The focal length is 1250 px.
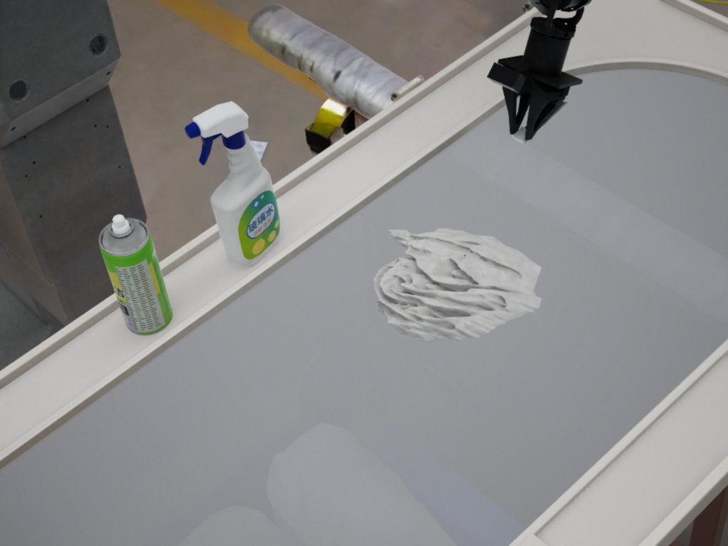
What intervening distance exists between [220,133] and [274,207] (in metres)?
0.164

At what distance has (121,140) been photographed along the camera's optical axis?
70.22 inches

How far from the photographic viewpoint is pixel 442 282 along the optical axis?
162.8 cm

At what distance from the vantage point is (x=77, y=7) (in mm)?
1536

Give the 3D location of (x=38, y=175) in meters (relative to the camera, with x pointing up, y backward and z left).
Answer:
(0.133, -1.708, 0.444)

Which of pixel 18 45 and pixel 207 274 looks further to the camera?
pixel 207 274

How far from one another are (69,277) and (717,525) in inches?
43.07

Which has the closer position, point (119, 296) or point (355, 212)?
point (119, 296)

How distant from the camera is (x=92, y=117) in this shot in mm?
1724

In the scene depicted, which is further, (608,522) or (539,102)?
(539,102)

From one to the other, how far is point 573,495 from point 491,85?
0.759 metres

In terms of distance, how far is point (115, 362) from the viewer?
5.355 ft

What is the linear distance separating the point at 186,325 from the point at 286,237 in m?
0.206

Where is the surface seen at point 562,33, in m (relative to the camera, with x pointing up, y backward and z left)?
(0.323, -1.691, -0.269)

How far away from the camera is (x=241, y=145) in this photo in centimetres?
160.2

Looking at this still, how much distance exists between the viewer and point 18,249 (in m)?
1.848

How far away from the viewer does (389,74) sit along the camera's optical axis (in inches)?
79.68
